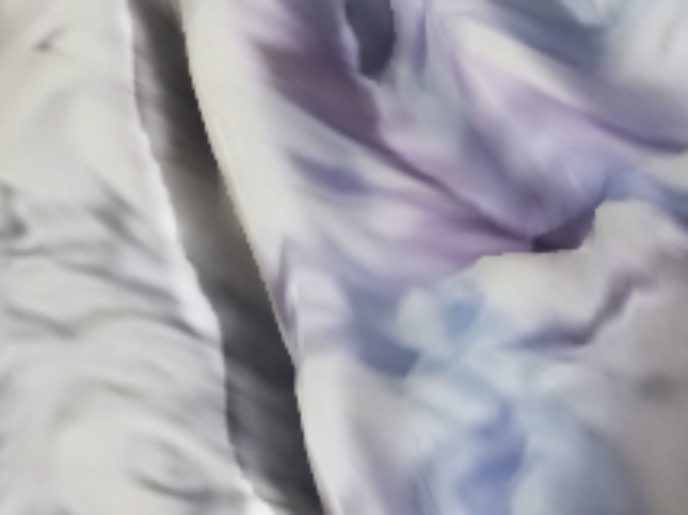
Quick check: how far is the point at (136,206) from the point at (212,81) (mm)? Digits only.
12
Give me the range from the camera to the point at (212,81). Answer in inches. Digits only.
6.1
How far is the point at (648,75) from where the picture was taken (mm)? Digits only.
151
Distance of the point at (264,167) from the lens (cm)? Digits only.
15.0
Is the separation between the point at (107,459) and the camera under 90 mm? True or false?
False
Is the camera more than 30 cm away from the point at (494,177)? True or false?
False
